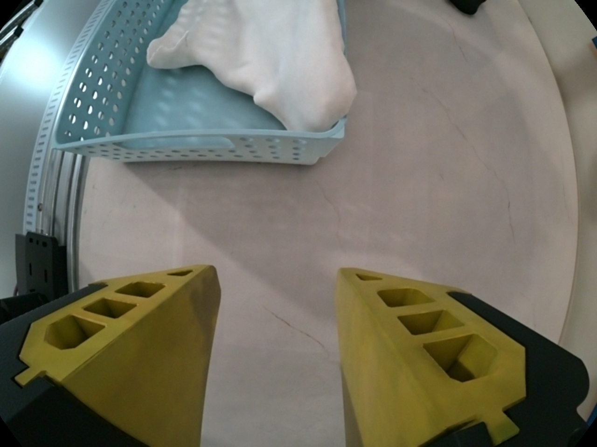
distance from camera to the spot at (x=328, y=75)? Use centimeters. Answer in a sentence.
From where the picture was taken, the spot at (x=328, y=75) is about 10.6 cm away.
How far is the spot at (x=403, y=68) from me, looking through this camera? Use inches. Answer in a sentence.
Along the camera's viewing axis, the spot at (x=403, y=68) is 8.2 in out.
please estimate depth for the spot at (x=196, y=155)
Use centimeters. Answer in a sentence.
The distance between the lens and the spot at (x=196, y=155) is 17.3 cm.
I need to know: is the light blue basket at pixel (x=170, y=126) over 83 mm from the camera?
Yep
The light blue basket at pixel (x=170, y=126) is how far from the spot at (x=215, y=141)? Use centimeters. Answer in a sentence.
The spot at (x=215, y=141) and the light blue basket at pixel (x=170, y=126) are 5.1 cm apart.
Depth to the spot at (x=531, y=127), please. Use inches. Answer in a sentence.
The spot at (x=531, y=127) lies at roughly 8.5 in from the camera.
